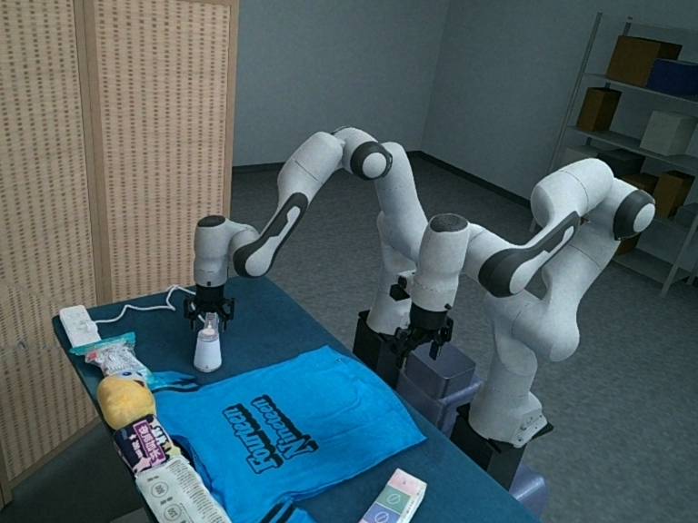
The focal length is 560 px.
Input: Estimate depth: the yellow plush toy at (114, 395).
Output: approx. 4.2 ft
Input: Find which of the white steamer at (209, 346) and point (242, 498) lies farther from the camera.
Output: the white steamer at (209, 346)
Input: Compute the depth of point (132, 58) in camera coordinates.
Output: approx. 5.9 ft
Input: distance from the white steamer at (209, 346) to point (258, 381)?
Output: approx. 0.5 ft
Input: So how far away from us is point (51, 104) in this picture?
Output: approx. 5.4 ft
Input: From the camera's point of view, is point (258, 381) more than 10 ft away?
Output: no
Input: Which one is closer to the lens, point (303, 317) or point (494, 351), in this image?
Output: point (494, 351)
